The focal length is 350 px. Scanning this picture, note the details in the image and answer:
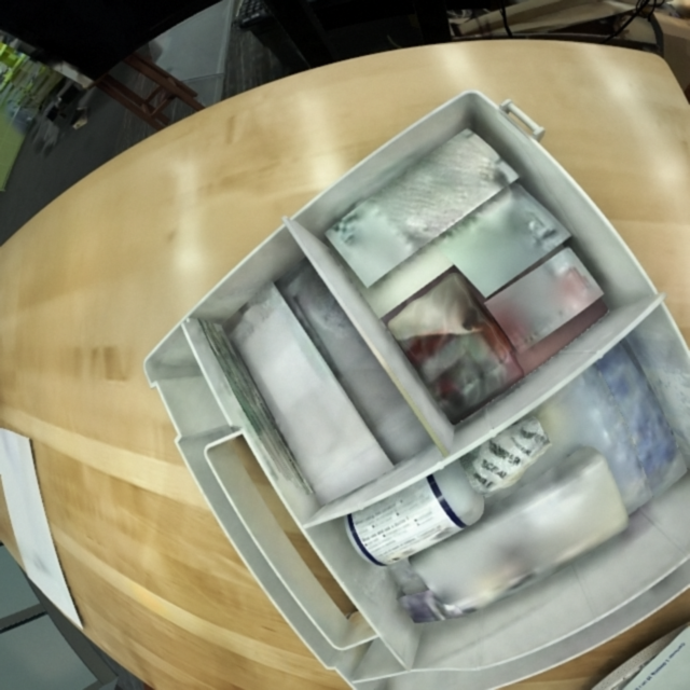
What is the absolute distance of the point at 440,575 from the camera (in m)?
0.13

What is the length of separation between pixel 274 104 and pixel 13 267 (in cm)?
46.6

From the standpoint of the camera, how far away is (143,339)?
21.8cm

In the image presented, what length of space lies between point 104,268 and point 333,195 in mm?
225

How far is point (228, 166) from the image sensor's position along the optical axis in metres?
0.20

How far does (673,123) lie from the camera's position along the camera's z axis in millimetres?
108

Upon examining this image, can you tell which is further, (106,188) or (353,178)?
(106,188)

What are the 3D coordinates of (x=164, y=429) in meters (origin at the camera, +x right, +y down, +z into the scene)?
(-0.120, 0.056, 0.209)

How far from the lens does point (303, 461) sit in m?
0.15

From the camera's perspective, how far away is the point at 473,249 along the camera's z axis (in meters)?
0.13

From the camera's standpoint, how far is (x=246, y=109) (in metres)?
0.20

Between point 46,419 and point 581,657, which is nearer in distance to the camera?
point 581,657

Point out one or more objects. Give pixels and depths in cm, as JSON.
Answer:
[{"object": "small square packet", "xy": [435, 343], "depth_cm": 13.7}, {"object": "white paper sheet", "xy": [43, 554], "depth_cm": 30.3}]

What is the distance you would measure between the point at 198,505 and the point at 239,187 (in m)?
0.20

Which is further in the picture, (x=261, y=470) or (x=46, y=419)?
(x=46, y=419)

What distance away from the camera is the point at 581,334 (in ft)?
0.42

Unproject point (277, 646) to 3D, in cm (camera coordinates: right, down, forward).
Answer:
(-4.6, 20.6, 17.6)

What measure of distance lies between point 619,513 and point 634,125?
19.4 centimetres
